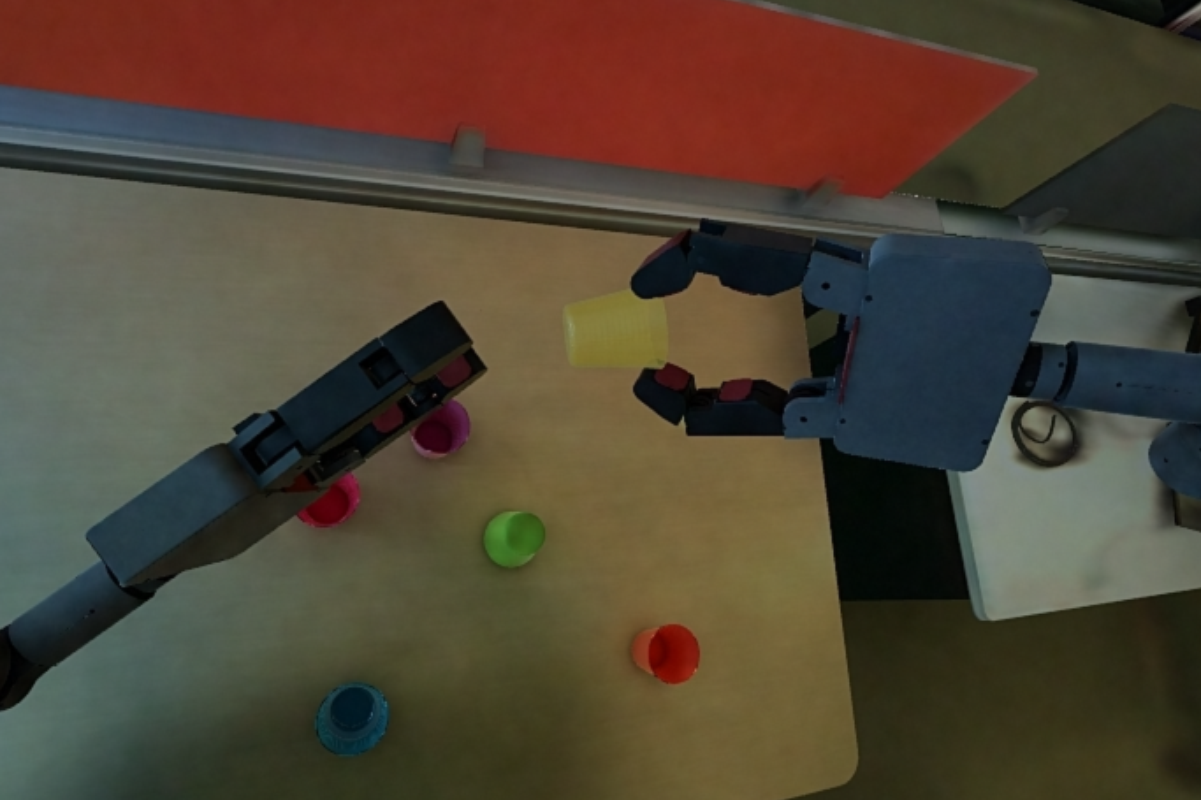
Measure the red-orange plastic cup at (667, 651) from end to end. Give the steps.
Physical span ≈ 8.1 cm
Endpoints: (647, 631), (691, 675)
Span in the image = √((691 - 647)² + (675 - 631)²) = 62 px
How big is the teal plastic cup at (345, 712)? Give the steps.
Physical span ≈ 7.7 cm
Endpoints: (327, 694), (376, 743)
Span in the image = √((376 - 327)² + (743 - 694)²) = 69 px
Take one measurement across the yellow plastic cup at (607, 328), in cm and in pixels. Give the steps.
Physical span ≈ 8.8 cm
Endpoints: (564, 328), (668, 328)
Span in the image = 668 - 564 = 104 px
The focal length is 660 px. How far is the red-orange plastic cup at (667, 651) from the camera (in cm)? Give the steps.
Depth = focal length · physical span / span in the image = 660 · 8.1 / 62 = 86.2 cm
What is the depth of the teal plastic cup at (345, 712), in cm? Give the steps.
Depth = focal length · physical span / span in the image = 660 · 7.7 / 69 = 73.7 cm
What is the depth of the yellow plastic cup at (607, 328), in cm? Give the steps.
Depth = focal length · physical span / span in the image = 660 · 8.8 / 104 = 55.8 cm
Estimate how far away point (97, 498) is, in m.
0.763
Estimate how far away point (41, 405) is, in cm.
76.5
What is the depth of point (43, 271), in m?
0.795
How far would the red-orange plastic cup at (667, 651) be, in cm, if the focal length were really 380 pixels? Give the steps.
Depth = focal length · physical span / span in the image = 380 · 8.1 / 62 = 49.6 cm
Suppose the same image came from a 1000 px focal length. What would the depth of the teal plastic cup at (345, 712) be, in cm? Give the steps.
Depth = focal length · physical span / span in the image = 1000 · 7.7 / 69 = 111.6 cm
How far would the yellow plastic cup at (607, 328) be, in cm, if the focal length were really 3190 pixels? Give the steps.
Depth = focal length · physical span / span in the image = 3190 · 8.8 / 104 = 269.9 cm
